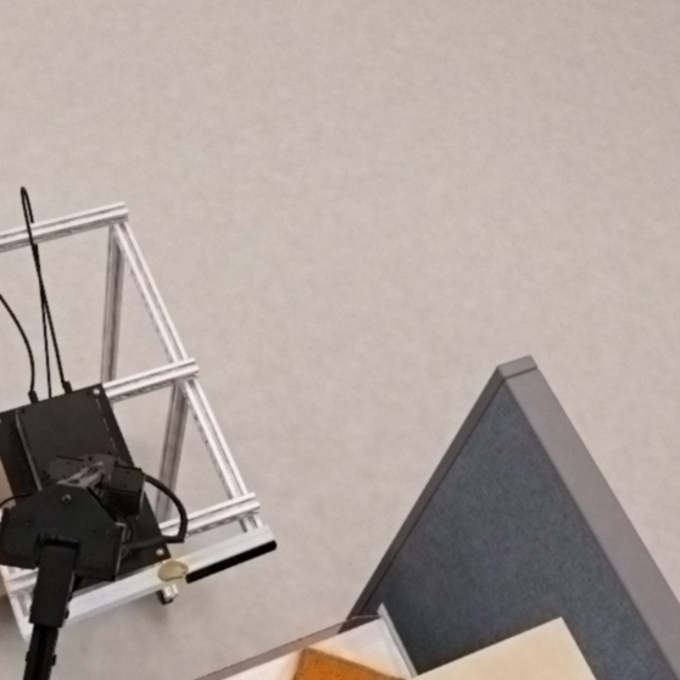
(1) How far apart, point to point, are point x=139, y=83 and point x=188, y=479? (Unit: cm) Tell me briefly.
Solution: It's about 90 centimetres.
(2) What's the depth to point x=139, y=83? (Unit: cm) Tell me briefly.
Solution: Point x=139, y=83 sits about 276 centimetres away.
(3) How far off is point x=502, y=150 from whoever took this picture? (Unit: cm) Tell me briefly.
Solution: Approximately 283 centimetres.
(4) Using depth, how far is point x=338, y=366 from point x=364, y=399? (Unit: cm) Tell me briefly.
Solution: They're about 8 centimetres apart.
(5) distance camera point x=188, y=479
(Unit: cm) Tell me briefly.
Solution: 230 centimetres, roughly.
